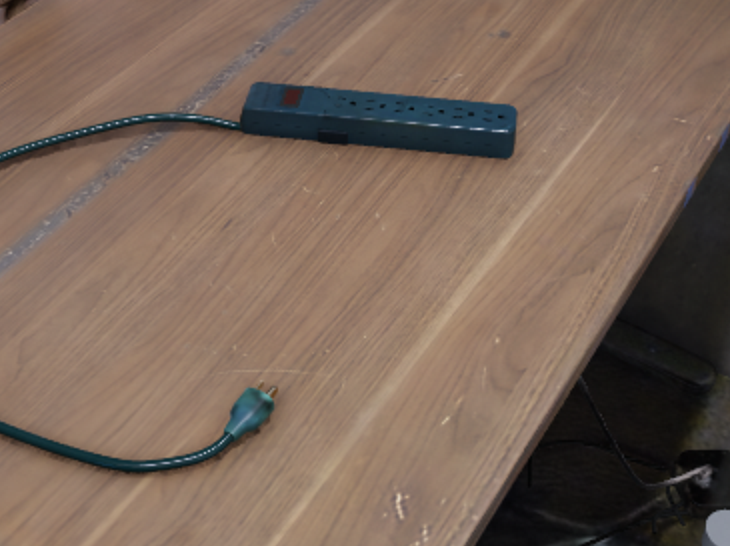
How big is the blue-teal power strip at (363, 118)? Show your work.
Actual span ≈ 26.2 cm
Opposite edges: (242, 107), (515, 133)
Span in pixels = √((515 - 242)² + (133 - 107)²) = 274 px
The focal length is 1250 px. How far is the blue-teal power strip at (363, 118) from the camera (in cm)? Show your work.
Distance from the camera = focal length · actual span / span in pixels = 1250 · 26.2 / 274 = 119.5 cm
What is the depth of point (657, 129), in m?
1.230
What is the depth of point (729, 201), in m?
1.927
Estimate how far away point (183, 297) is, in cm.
104.0
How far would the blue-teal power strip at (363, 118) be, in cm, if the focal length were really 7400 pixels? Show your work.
Distance from the camera = focal length · actual span / span in pixels = 7400 · 26.2 / 274 = 707.6 cm
